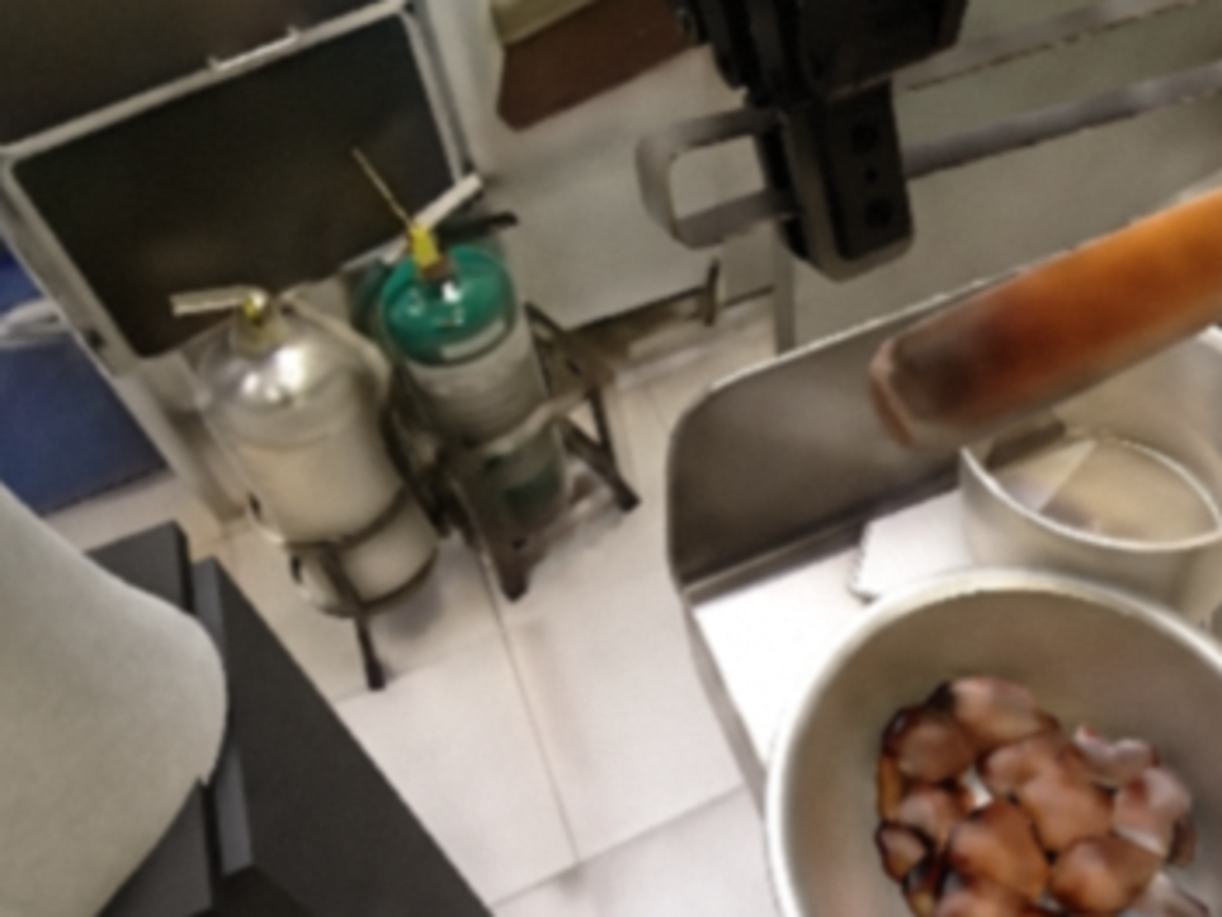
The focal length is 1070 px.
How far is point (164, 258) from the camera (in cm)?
97.9
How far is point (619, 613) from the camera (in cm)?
134.6
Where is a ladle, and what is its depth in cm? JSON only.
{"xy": [1126, 286], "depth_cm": 25.6}
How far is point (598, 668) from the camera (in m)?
1.297
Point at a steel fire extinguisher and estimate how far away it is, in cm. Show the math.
Location: (293, 380)
Endpoints: (240, 472), (388, 373)
Size in pixels = sqrt((388 - 240)^2 + (472 - 373)^2) = 178 px
Real size: about 18.4 cm
Distance = focal length * real size / size in pixels = 1070 * 18.4 / 178 = 110.6 cm
